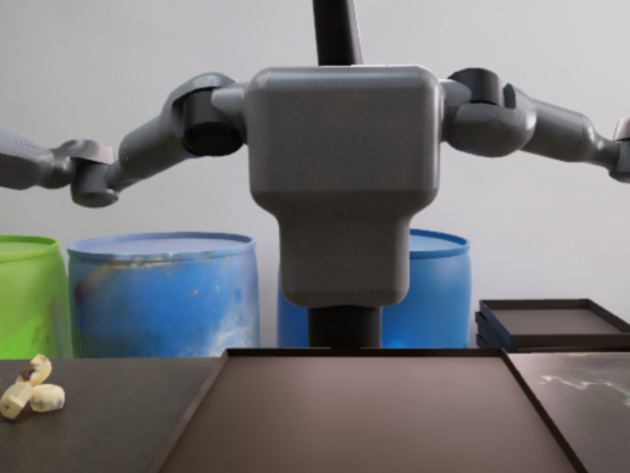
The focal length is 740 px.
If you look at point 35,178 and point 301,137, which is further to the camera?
point 35,178

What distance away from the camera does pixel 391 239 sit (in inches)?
46.35

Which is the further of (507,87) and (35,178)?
(35,178)

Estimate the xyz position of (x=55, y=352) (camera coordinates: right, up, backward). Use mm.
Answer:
(-788, -353, -2241)

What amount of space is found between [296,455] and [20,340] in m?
1.650

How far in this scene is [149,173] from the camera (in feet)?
4.344

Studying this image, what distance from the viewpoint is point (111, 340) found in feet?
6.792

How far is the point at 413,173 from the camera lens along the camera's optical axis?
3.751 feet

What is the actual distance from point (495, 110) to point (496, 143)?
5.4 centimetres

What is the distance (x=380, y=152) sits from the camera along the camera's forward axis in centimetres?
114.0

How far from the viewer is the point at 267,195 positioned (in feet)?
3.787

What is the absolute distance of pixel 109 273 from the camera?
205.1 centimetres

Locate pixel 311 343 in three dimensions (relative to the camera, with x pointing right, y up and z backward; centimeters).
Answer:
(-0.6, -18.1, -125.1)

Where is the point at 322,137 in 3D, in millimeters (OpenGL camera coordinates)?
(11, 152, -1138)

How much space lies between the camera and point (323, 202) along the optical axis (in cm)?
115.7

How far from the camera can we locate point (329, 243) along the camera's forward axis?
1179 mm

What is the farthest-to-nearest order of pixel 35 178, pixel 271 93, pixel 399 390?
pixel 35 178 → pixel 271 93 → pixel 399 390

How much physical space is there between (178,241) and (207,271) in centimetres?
43.0

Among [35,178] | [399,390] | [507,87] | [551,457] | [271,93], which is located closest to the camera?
[551,457]

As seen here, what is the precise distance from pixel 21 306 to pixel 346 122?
1379 mm

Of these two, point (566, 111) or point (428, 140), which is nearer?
point (428, 140)

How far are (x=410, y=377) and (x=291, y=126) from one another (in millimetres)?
432

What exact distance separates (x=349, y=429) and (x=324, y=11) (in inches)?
26.76
